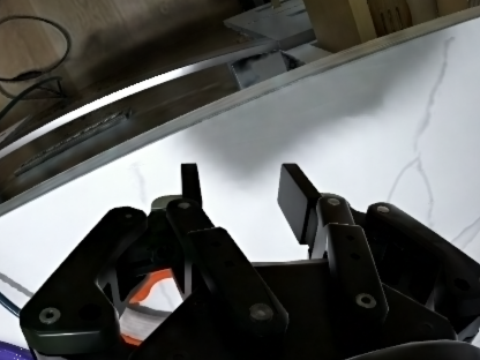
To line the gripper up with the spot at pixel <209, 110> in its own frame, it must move 1.0 cm up.
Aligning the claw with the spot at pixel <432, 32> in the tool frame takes 15.6 cm right and 8.0 cm up.
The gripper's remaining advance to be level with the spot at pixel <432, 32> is 7.7 cm.
